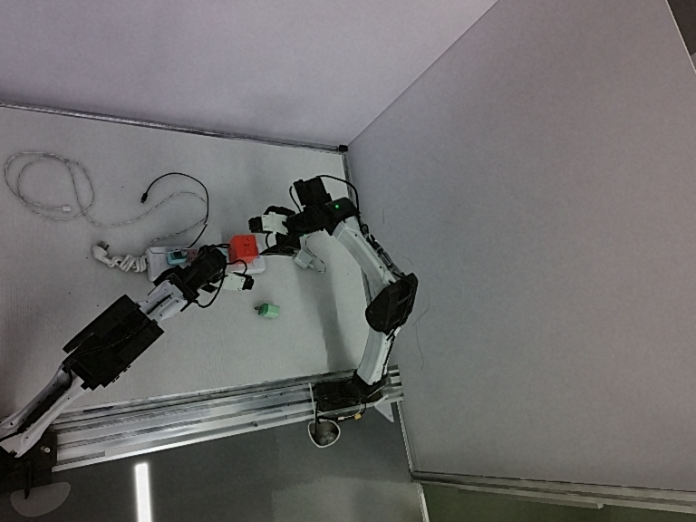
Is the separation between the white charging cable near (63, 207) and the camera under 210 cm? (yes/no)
yes
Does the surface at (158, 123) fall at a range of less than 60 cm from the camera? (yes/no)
no
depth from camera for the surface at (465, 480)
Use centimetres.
approximately 122.4 cm
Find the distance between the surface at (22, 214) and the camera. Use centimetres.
approximately 110.2 cm
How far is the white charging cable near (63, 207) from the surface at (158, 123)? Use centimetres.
approximately 36.1 cm
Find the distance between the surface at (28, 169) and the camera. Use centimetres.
approximately 113.7 cm
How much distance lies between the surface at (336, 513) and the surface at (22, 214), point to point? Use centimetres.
approximately 104.3 cm
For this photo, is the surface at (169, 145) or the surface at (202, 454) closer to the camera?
the surface at (202, 454)
